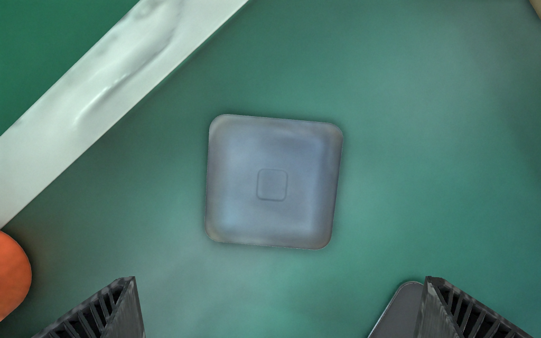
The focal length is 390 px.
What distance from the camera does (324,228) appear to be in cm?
22.4

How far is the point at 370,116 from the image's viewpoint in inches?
8.44

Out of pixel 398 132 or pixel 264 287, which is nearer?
pixel 398 132

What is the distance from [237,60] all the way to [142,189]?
91 millimetres

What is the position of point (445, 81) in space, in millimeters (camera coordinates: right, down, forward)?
(94, -47, 210)

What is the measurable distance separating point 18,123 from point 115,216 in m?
0.074

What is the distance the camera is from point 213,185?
22.0 cm

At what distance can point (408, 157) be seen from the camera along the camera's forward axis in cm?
21.8

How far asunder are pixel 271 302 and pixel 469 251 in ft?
0.397

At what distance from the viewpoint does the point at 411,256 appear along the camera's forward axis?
230mm

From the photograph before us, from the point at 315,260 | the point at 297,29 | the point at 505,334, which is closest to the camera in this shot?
the point at 505,334

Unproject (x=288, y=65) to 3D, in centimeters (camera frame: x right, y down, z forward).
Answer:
(1.0, -5.6, 21.0)

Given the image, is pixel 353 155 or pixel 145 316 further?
pixel 145 316

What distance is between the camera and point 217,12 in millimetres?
204

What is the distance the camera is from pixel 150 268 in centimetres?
23.5

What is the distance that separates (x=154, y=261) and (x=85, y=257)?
4.1cm

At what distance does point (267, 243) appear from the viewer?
226 millimetres
